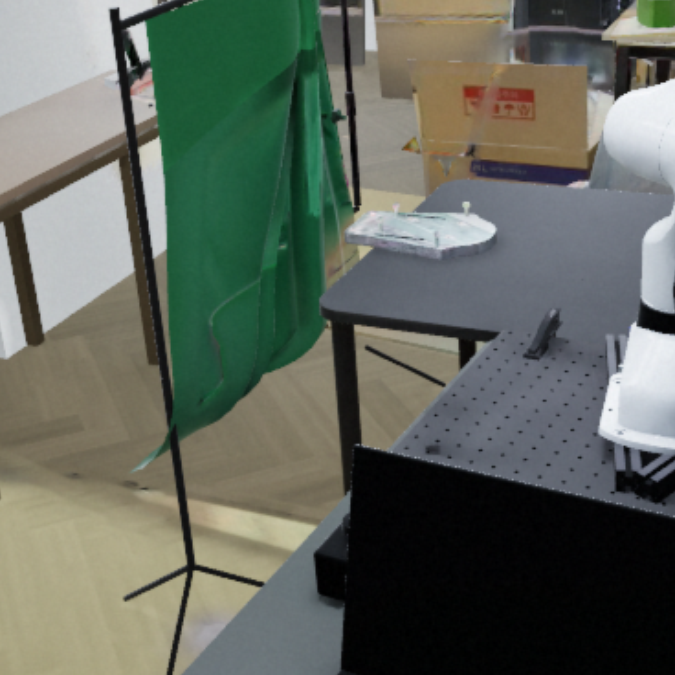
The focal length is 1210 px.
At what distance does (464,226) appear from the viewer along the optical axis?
88.13 inches

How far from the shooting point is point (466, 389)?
1684 mm

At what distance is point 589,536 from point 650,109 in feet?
1.981

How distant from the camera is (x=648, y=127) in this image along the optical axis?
1.410 m

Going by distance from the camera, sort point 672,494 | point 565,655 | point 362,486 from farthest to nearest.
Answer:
point 672,494, point 362,486, point 565,655

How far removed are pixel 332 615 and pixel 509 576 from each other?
274 millimetres

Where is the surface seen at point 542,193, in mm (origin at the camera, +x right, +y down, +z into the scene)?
(415, -292, 2436)

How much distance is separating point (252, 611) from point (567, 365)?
2.120 feet

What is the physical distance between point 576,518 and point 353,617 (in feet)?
0.844

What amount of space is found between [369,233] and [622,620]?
50.89 inches

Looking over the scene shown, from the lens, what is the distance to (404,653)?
1147mm

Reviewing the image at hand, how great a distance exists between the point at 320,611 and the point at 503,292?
0.857m

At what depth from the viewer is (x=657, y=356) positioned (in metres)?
1.466

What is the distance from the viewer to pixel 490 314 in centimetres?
193.8

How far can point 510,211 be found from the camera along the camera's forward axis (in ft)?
7.720

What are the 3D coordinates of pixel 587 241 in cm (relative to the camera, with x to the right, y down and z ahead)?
(45.5, -17.5, 219.0)

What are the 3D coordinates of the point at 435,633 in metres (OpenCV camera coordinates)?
(0.091, 0.273, 1.127)

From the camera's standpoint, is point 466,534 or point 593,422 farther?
point 593,422

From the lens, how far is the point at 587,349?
1.766m

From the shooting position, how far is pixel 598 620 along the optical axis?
3.425 feet

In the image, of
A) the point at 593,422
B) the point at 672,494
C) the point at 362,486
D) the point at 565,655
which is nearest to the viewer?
the point at 565,655

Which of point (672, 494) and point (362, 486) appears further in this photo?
point (672, 494)

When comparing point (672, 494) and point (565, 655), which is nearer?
point (565, 655)
